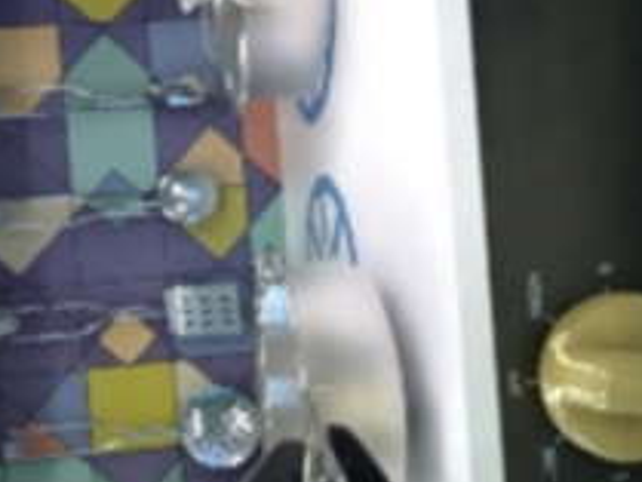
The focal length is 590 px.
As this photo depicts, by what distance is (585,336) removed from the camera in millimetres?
142

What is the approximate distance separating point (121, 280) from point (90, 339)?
0.039 meters

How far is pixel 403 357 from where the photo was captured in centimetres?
17.9

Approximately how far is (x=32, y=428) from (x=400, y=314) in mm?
251

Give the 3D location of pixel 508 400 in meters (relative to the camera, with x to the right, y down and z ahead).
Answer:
(0.042, 0.038, 0.146)

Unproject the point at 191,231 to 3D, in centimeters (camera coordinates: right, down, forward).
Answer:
(-8.1, -0.5, 35.0)

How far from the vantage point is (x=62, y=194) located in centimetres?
33.3

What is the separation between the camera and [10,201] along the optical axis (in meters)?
0.315

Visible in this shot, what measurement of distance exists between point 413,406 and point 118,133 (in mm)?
250

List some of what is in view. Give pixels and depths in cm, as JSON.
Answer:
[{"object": "silver slotted spatula", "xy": [198, 308], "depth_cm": 33.3}, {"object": "silver pot lid", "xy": [228, 53], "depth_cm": 23.8}, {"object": "silver ladle", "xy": [179, 194], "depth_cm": 33.2}]

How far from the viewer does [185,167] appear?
0.351 metres

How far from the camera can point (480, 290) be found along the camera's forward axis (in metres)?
0.144

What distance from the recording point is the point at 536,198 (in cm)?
14.9

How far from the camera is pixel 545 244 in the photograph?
0.149 metres
